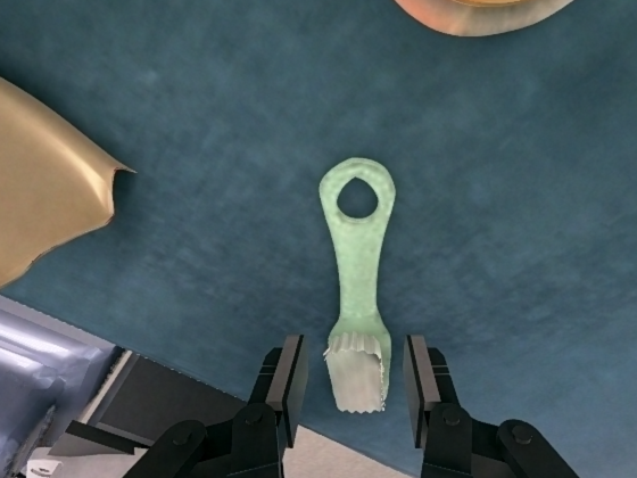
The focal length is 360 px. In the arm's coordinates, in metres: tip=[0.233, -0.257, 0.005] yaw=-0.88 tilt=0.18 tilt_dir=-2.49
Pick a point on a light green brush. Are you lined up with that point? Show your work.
Light green brush: pixel (357, 340)
Where the gripper would land: (357, 291)
Error right in the image ≈ 0.000 m
Error up in the image ≈ -0.030 m
Image right, in the arm's axes = (cos(yaw), sin(yaw)) = (cos(-0.88), sin(-0.88)) = (0.637, -0.771)
Image up, in the arm's axes = (-sin(yaw), cos(yaw)) = (0.771, 0.637)
Move = error right × image right + error up × image up = 0.000 × (0.637, -0.771) + (-0.030) × (0.771, 0.637) = (-0.023, -0.019) m
New position = tip + move = (0.233, -0.257) + (-0.023, -0.019) = (0.210, -0.276) m
Distance to move = √((-0.023)² + (-0.019)²) = 0.030 m
Lined up (within 0.02 m)? 0.030 ≥ 0.02, so no
